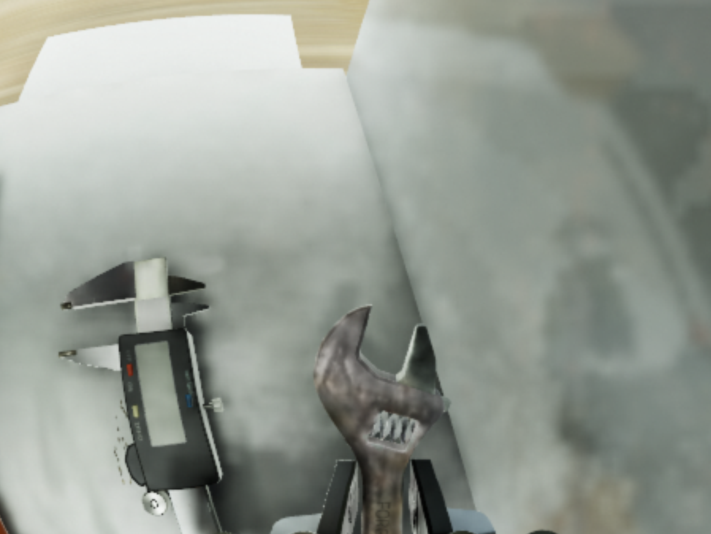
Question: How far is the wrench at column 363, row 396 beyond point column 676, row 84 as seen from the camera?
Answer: ~2.5 inches.

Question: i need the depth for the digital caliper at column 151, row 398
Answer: ~5.0 inches.

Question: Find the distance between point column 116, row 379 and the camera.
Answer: ~5.5 inches.

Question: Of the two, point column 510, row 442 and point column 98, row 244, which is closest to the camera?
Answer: Point column 510, row 442.

